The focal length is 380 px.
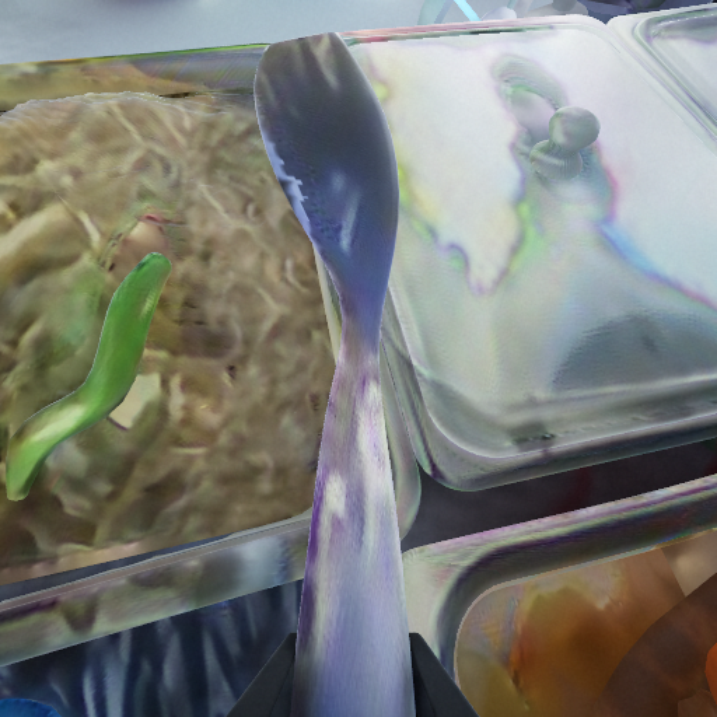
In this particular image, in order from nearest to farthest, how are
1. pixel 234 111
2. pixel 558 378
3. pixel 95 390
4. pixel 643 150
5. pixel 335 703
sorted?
pixel 335 703 → pixel 95 390 → pixel 558 378 → pixel 643 150 → pixel 234 111

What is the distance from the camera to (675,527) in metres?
0.155

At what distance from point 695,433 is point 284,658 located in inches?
7.49

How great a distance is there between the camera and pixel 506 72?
266mm

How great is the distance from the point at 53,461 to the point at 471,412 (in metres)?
0.175

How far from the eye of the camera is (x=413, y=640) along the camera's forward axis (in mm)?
88

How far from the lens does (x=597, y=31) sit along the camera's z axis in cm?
32.0

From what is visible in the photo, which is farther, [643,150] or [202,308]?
[643,150]

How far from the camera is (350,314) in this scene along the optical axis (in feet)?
0.434

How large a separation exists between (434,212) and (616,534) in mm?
176

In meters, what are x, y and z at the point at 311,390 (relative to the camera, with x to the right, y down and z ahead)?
(-0.023, 0.016, 0.190)

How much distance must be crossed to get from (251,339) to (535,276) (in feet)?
0.490

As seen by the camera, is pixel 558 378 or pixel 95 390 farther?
pixel 558 378

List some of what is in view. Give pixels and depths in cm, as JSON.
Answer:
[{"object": "rectangular food tray", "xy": [430, 447], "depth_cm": 16.5}, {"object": "green chilli", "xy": [41, 426], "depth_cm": 14.6}, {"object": "purple serving spatula", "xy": [346, 625], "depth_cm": 8.5}]

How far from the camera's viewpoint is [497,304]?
189 mm

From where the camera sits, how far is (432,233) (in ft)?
0.686

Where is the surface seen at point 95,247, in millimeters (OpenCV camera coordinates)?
(-127, -54, 185)

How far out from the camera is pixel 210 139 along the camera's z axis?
260 mm
